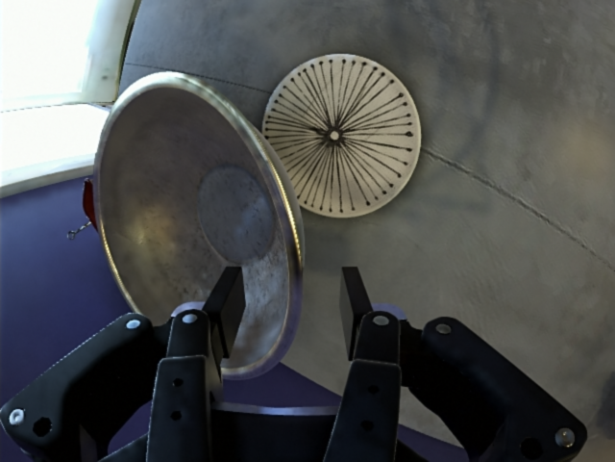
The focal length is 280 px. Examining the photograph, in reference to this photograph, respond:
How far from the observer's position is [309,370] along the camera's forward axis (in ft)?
0.796

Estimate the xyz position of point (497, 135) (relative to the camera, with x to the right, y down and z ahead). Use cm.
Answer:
(10.9, -5.5, 13.1)

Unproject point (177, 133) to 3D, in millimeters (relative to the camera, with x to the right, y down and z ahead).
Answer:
(-100, -75, 193)

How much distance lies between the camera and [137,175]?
0.209m

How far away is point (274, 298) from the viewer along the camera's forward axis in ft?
0.645

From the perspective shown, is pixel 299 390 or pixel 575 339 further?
pixel 299 390

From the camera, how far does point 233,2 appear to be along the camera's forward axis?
166 millimetres

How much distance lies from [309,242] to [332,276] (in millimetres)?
30

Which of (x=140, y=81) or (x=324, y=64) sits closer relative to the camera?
(x=140, y=81)

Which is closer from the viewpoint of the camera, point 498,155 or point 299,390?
point 498,155

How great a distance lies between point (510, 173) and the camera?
0.133 meters

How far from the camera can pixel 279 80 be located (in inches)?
6.85

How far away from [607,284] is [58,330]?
0.493 meters

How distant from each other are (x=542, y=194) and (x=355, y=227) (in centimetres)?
12.5

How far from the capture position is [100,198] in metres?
0.190

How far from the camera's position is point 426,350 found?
7.1 centimetres

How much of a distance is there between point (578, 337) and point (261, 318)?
0.813 feet

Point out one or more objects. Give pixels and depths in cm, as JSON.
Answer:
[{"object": "white round disc", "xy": [324, 137], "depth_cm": 16.7}]
